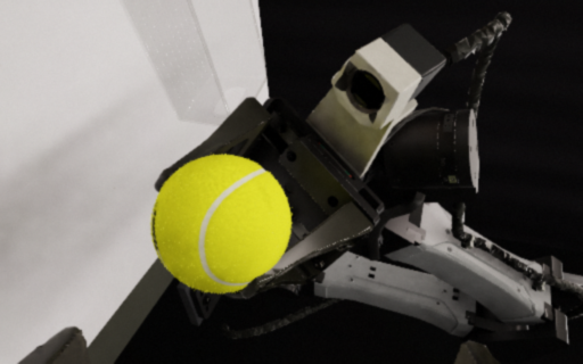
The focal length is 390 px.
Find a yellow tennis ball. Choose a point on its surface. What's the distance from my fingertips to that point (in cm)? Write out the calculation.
Where the fingertips would meet: pixel (273, 351), depth ≈ 9.7 cm
Yellow tennis ball: pixel (213, 228), depth ≈ 15.7 cm
Ahead = object depth - fingertip depth = 15.7 - 9.7 = 6.0 cm
Right of the fingertips ≈ -2.7 cm
Down from the fingertips ≈ -2.4 cm
Total distance = √(ahead² + right² + down²) = √(6.0² + (-2.7)² + (-2.4)²) = 7.0 cm
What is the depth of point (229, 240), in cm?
15.8
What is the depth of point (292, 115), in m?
0.250
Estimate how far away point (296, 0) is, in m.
1.574
